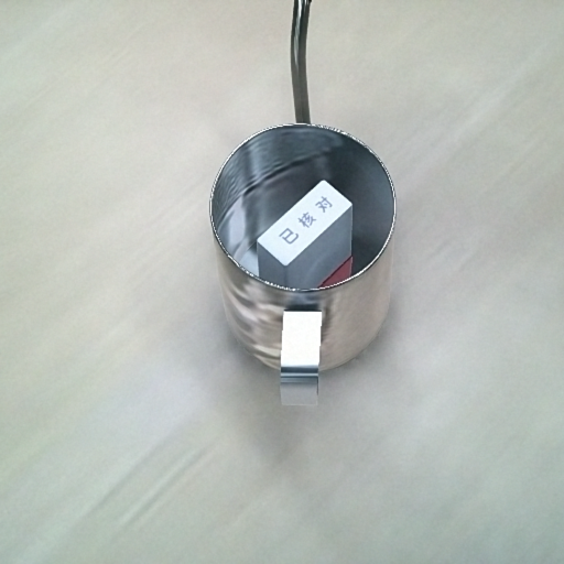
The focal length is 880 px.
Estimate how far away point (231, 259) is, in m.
0.285
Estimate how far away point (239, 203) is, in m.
0.334
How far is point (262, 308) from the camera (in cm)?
30.0
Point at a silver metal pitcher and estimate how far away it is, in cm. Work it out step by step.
Pixel: (279, 331)
Opposite edges: (209, 202), (396, 202)
Span in pixels = 396 - 209 = 187 px
Physical span ≈ 6.5 cm
Distance = focal length · physical span / span in pixels = 880 · 6.5 / 187 = 30.6 cm
